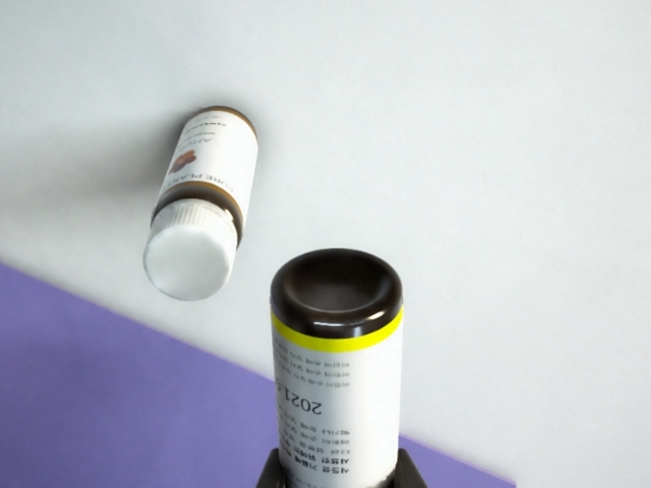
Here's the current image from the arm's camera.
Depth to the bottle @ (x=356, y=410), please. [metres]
0.162
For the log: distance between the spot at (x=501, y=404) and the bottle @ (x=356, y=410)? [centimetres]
18.4
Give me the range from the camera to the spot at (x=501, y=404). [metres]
0.334
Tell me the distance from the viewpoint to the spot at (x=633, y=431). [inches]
13.4
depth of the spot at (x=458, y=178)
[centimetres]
29.0
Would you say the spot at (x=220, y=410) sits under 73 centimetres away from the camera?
Yep
